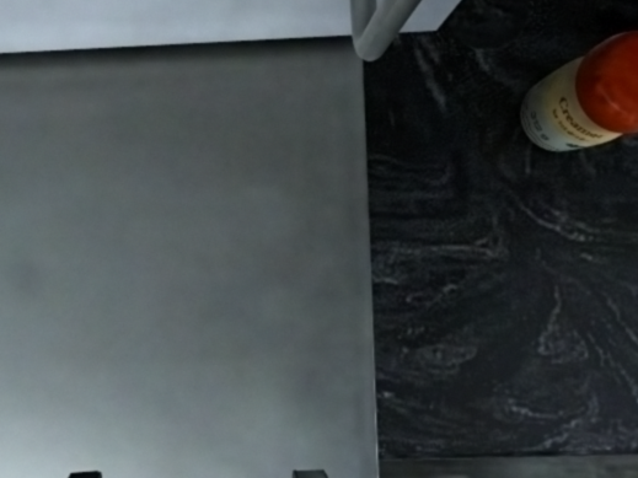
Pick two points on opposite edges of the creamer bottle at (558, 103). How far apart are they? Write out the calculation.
Physical size ≈ 7.1 cm
Edge pixels: (545, 77), (580, 148)
Size in the image = √((580 - 545)² + (148 - 77)²) = 79 px
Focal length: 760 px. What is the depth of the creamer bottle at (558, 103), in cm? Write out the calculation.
Distance from the camera = focal length × physical size / size in the image = 760 × 7.1 / 79 = 68.3 cm
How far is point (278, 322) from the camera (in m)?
0.304
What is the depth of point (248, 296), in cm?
30.5
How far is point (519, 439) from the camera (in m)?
0.727
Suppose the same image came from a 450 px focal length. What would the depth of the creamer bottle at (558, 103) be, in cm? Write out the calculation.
Distance from the camera = focal length × physical size / size in the image = 450 × 7.1 / 79 = 40.4 cm
